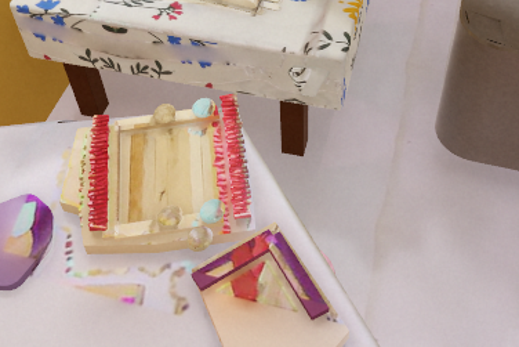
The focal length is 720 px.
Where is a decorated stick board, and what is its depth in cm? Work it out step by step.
Pixel: (156, 183)
Opposite edges: (60, 195), (248, 167)
Apparent span = √((248 − 60)² + (195 − 167)²) = 190 px
Actual span ≈ 15.0 cm
Distance from the camera = focal length × actual span ÷ apparent span = 720 × 15.0 ÷ 190 = 56.8 cm
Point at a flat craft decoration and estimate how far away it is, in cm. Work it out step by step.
Pixel: (232, 284)
Opposite edges: (217, 335), (314, 280)
Apparent span = √((314 − 217)² + (335 − 280)²) = 112 px
Actual span ≈ 7.7 cm
Distance from the camera = focal length × actual span ÷ apparent span = 720 × 7.7 ÷ 112 = 49.5 cm
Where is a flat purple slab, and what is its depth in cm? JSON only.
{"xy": [10, 226], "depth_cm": 56.1}
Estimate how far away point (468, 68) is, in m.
0.765
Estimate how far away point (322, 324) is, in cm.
49.6
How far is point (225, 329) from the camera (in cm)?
49.5
